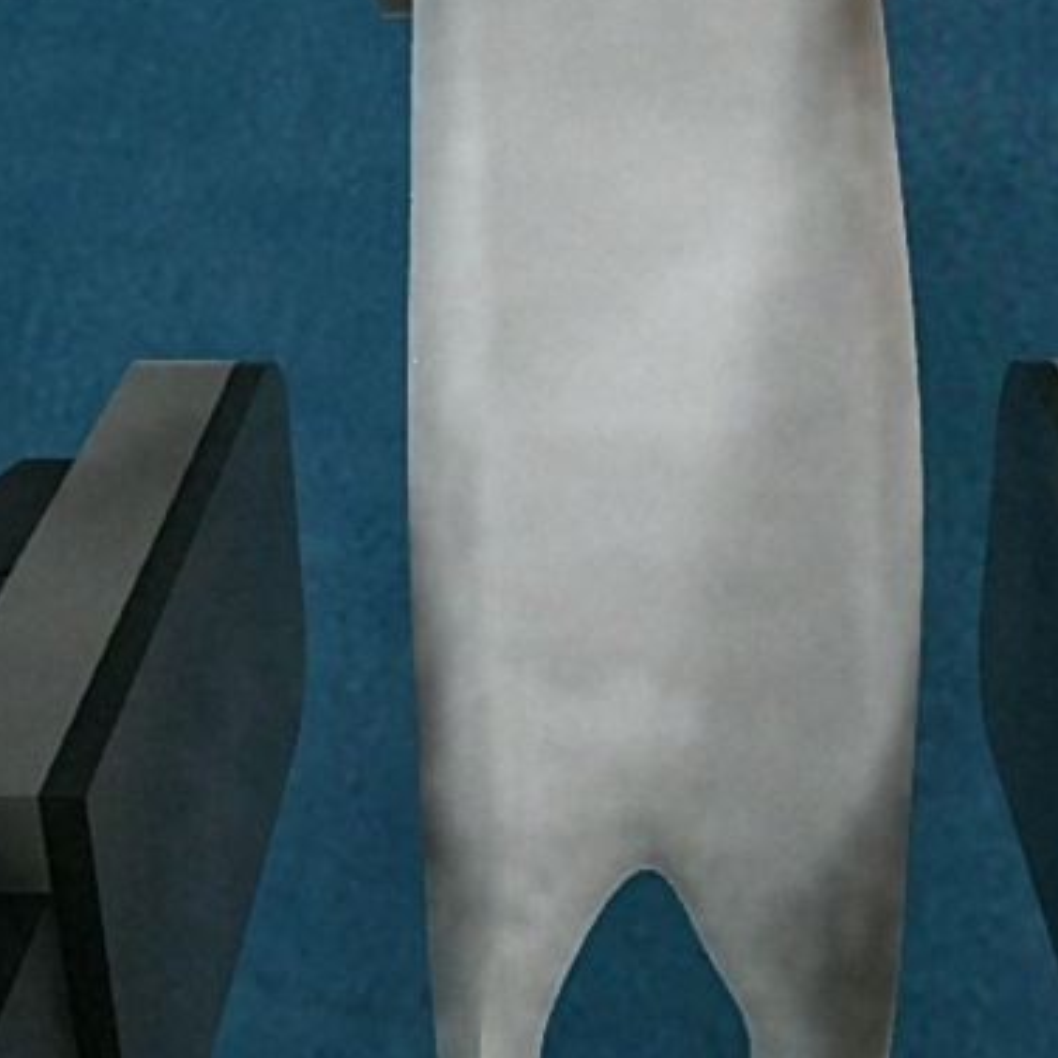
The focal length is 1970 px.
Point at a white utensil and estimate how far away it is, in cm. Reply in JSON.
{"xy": [597, 316], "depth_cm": 8.7}
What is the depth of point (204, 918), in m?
0.08
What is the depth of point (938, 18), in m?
0.29
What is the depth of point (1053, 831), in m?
0.09
